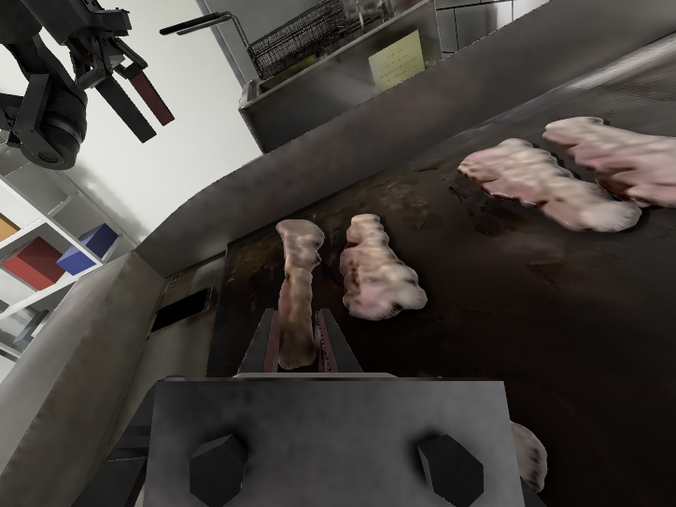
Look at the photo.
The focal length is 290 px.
the metal griddle surround at column 313, row 173 depth	32.0 centimeters
the wire fry basket at column 169, row 30 observed depth	56.0 centimeters
distance camera to the bacon strip at column 294, row 313	17.7 centimeters
shallower of pixel column 394, row 191 and pixel column 565, row 499	pixel column 565, row 499
proximity winner pixel column 583, row 55 vs pixel column 485, row 155	pixel column 485, row 155
depth reading for pixel column 543, row 37	29.6 centimeters
